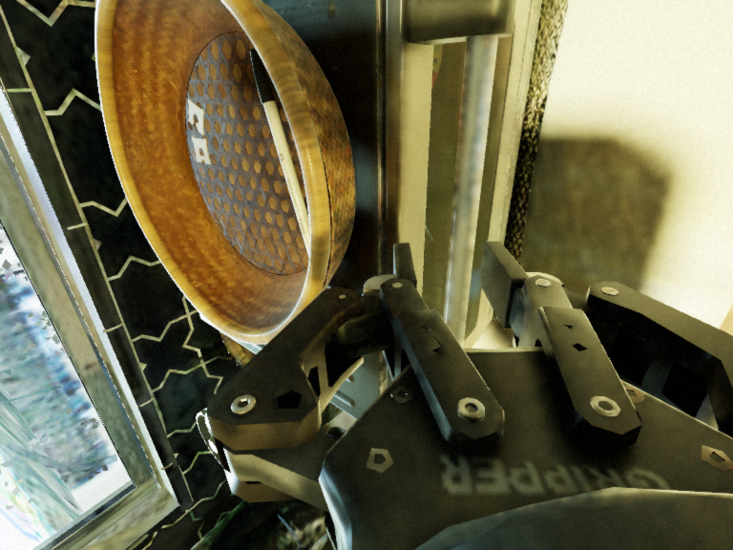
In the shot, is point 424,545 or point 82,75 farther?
point 82,75

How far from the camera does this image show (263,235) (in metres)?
0.308

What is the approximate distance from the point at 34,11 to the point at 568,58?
54.0 cm

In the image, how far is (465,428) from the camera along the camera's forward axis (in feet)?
0.220

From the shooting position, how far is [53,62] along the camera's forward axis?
16.12 inches

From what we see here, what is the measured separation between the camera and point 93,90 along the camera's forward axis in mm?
443

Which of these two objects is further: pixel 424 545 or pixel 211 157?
pixel 211 157

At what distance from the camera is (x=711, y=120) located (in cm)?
29.9

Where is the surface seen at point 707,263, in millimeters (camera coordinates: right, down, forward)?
(308, -11, 335)

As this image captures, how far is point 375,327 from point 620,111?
0.351 meters

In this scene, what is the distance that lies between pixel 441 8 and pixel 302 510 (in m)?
0.841

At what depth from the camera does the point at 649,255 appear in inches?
14.20

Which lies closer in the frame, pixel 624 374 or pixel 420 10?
pixel 624 374

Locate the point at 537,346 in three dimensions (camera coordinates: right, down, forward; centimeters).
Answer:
(4.7, 2.0, 10.2)

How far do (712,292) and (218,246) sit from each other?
0.461 metres

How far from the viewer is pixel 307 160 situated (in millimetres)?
174

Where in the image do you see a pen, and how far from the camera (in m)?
(300, 205), 0.253 m

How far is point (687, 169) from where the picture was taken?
12.58 inches
